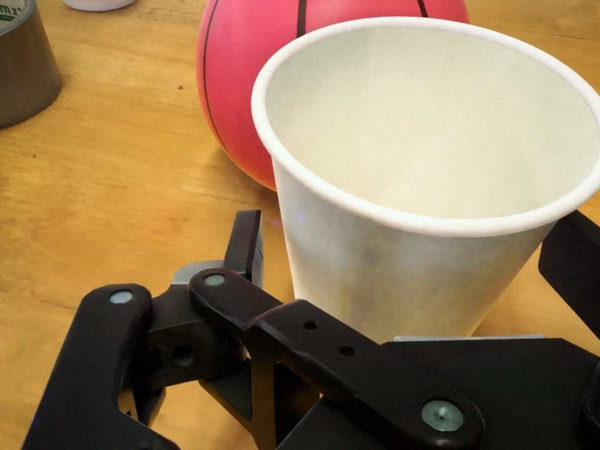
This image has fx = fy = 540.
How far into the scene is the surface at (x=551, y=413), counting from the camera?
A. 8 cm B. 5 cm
A.
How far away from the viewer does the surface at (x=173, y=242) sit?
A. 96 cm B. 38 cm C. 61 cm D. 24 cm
D.
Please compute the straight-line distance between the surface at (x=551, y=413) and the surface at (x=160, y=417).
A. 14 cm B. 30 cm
A.
